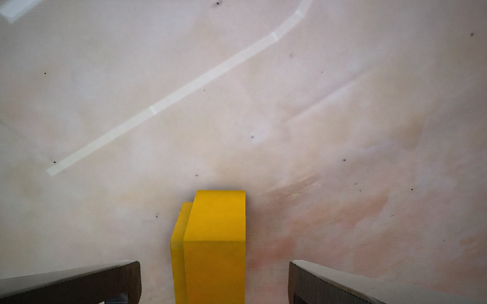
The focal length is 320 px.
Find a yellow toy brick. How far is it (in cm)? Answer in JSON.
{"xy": [218, 242], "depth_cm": 9.8}
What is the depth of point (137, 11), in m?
0.10
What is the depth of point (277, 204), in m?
0.13
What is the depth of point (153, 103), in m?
0.12
